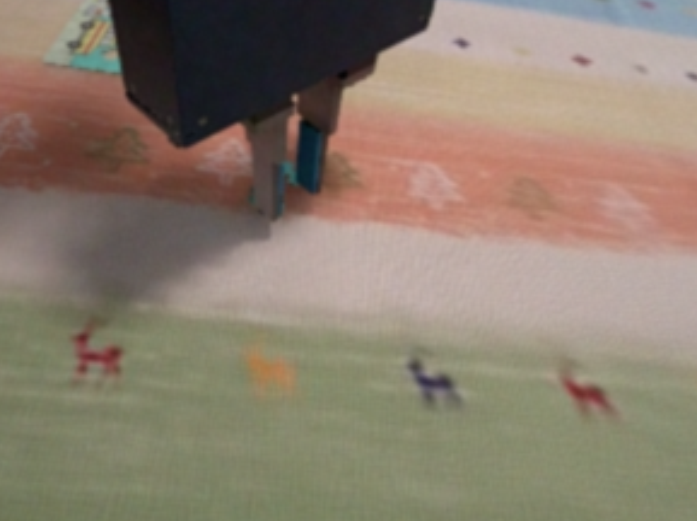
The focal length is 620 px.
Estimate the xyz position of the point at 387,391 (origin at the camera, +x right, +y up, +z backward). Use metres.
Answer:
(0.019, -0.063, -0.320)

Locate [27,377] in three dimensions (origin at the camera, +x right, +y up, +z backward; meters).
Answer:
(-0.149, -0.052, -0.296)

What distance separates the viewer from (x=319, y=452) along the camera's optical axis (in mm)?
296

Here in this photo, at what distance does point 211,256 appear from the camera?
0.354 m

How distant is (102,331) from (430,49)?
14.54 inches

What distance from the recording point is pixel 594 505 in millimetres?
302

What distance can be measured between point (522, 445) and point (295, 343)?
0.400ft

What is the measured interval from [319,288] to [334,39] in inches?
5.58

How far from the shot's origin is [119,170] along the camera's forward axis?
0.384 meters

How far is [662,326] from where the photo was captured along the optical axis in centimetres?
37.5

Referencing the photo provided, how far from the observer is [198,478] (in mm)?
281

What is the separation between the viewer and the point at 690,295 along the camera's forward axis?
395 millimetres

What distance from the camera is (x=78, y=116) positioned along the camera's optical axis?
0.408m

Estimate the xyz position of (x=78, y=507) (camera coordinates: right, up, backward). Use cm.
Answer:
(-11.0, -9.8, -26.7)

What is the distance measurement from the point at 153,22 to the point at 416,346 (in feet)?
0.693

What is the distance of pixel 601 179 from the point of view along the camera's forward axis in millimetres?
454
